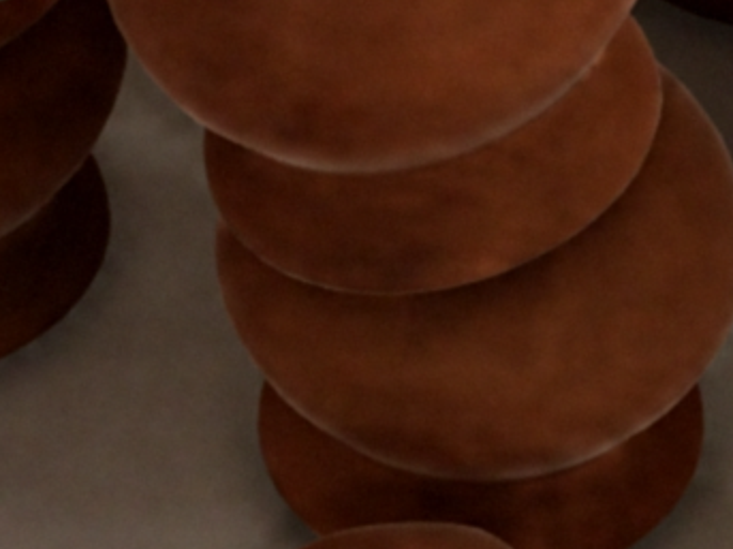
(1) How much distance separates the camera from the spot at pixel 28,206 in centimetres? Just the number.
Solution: 87.9
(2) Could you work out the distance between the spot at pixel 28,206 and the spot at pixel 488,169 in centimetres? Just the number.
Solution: 10.6
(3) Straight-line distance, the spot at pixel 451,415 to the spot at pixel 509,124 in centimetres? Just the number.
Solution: 5.6
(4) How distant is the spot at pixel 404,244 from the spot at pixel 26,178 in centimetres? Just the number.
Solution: 8.9
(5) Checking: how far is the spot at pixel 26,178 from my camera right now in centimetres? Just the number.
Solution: 87.0
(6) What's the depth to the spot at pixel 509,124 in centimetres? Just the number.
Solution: 79.5
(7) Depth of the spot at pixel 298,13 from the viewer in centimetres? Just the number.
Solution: 76.9
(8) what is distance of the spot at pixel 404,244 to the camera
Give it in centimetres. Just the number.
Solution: 80.8
